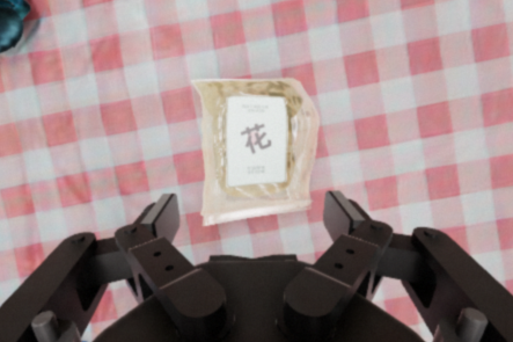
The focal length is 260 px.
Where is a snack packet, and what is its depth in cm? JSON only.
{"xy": [268, 152], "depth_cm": 20.1}
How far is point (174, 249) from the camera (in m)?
0.085
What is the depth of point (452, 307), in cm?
7.7
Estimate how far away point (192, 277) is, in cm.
6.9
